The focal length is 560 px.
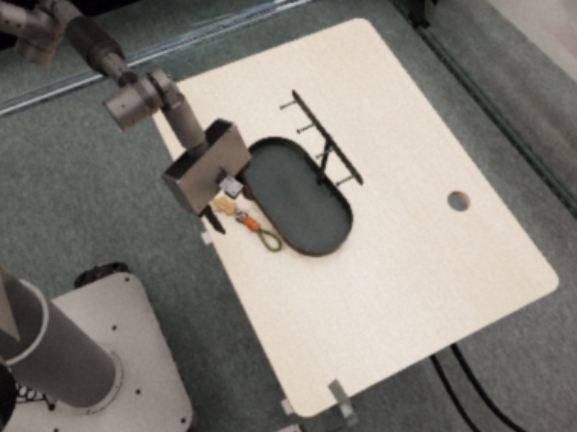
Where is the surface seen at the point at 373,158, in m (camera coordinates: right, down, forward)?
(0.190, -0.128, 1.259)

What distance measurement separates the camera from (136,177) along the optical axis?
2.041m

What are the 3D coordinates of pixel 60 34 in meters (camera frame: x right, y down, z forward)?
(-0.429, -0.342, 1.027)

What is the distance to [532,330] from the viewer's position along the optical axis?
1894mm

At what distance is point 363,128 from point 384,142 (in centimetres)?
5.9

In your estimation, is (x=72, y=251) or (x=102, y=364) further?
(x=72, y=251)

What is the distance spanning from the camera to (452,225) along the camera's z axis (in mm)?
1199

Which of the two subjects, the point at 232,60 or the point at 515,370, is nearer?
the point at 515,370

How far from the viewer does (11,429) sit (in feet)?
4.505

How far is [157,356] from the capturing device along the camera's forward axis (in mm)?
1477

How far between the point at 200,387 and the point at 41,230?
78.9 centimetres

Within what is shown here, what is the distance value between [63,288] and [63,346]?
2.876 ft

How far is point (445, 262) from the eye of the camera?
116.2 cm

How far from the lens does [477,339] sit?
1868mm

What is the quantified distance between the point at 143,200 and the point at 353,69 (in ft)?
3.218

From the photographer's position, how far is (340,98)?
1327 millimetres

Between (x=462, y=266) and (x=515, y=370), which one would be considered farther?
(x=515, y=370)

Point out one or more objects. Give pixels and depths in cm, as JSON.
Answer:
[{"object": "keychain", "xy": [245, 221], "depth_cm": 115.9}, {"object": "dark key stand", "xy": [318, 206], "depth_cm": 119.7}]
